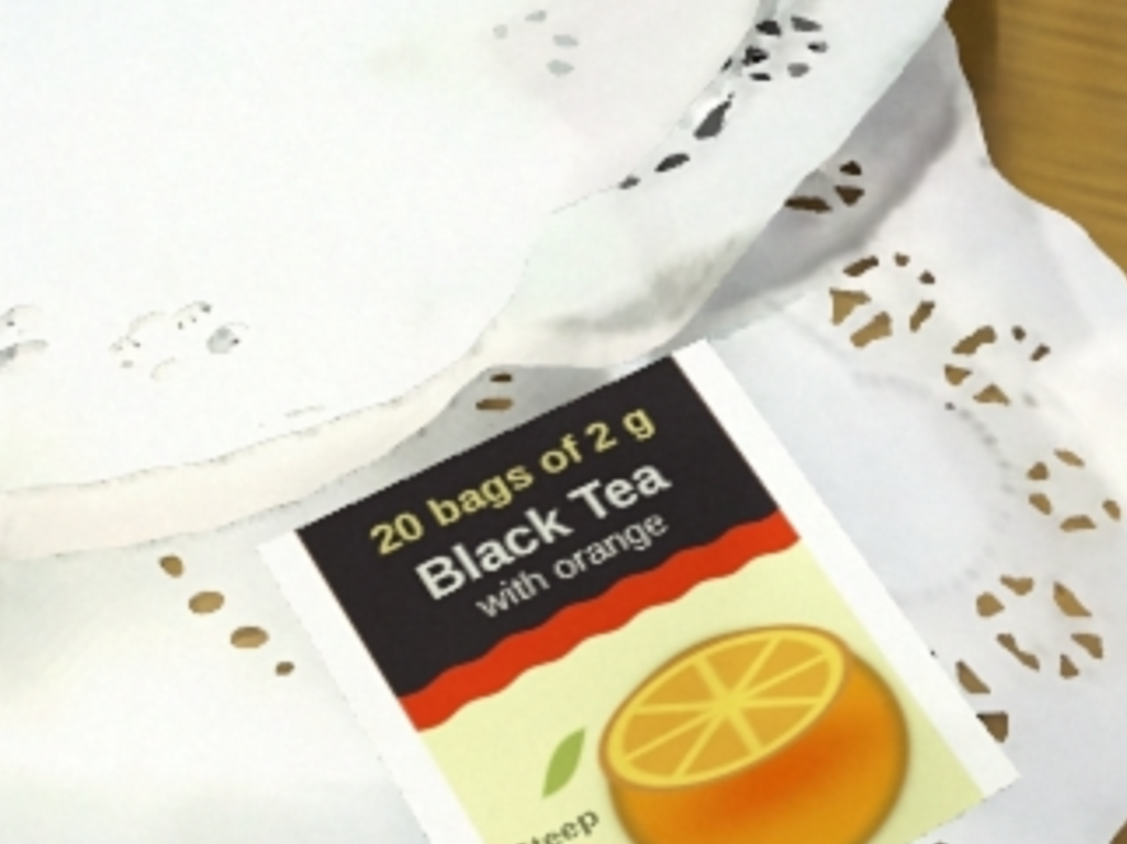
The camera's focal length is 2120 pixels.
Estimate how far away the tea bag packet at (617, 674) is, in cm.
22.8
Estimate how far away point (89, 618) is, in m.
0.221
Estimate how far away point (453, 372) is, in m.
0.236
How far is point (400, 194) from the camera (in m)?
0.243
